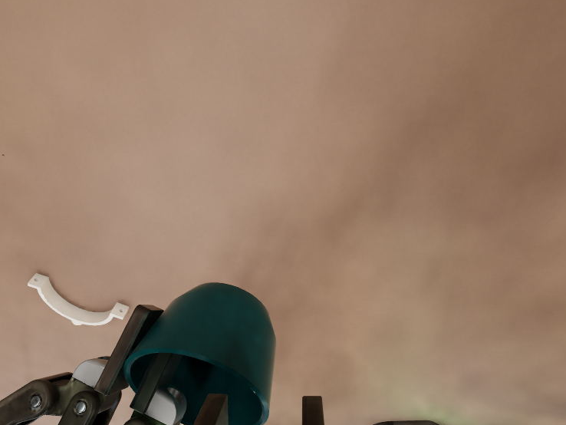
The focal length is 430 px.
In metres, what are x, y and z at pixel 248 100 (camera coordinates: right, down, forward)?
(-0.032, -0.106, 0.402)

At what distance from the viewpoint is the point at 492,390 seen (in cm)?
61.3

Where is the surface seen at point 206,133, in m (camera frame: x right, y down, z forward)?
(-0.078, -0.081, 0.434)

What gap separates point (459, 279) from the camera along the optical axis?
0.493 meters

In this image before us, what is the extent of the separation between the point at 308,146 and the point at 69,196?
314 mm

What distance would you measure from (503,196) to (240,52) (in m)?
0.283

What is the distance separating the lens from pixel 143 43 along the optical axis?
1.269ft

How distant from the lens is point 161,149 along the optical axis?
45.8cm

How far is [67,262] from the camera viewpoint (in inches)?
24.30

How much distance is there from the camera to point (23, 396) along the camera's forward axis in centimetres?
17.5

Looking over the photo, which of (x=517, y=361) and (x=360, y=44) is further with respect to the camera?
(x=517, y=361)

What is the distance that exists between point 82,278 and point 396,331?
459 mm

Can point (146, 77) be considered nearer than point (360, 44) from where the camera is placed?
No

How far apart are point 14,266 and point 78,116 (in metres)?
0.332

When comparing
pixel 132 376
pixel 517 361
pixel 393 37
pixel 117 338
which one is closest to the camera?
pixel 132 376

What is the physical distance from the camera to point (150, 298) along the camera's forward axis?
2.080ft

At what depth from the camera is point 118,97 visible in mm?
427
